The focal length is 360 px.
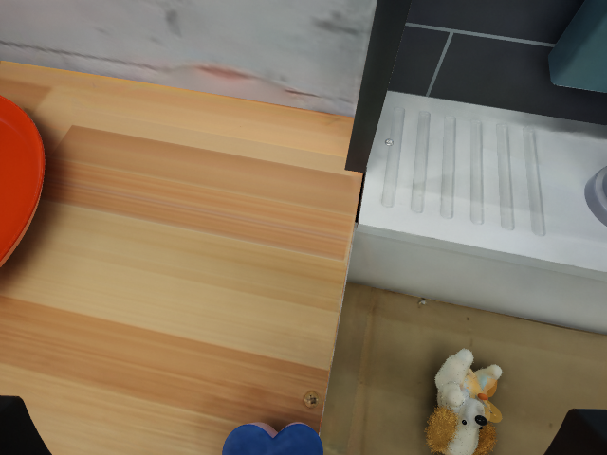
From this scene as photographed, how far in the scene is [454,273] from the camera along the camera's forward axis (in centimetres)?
25.4

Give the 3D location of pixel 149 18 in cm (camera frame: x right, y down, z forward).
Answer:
(-9.6, -13.0, 22.4)

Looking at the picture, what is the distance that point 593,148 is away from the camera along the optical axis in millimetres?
247

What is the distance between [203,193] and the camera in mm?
224

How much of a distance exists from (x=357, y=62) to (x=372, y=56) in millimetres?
57

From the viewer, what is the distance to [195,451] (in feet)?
0.53

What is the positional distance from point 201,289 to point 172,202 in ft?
0.20

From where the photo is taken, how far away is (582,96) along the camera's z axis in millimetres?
241

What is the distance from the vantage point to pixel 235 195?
22.4cm

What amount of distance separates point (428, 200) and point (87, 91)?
9.95 inches

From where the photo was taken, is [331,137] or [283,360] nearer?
[283,360]

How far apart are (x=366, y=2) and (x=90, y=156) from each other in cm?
19.2

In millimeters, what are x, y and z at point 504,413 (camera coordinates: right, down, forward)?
(141, 131, 254)

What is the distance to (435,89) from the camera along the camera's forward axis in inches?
10.27

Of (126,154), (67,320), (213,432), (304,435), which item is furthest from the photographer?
(126,154)

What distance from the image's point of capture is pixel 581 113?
25.3 cm

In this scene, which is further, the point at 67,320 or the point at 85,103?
the point at 85,103

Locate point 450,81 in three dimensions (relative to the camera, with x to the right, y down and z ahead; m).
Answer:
(0.103, -0.102, 0.253)

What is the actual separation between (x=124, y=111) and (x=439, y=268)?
0.814 ft

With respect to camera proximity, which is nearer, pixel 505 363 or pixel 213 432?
pixel 213 432

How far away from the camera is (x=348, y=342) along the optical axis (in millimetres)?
281

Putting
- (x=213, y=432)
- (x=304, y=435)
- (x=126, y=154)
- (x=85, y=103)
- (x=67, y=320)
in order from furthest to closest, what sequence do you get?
(x=85, y=103), (x=126, y=154), (x=67, y=320), (x=213, y=432), (x=304, y=435)

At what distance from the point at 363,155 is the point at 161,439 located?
18.1 centimetres
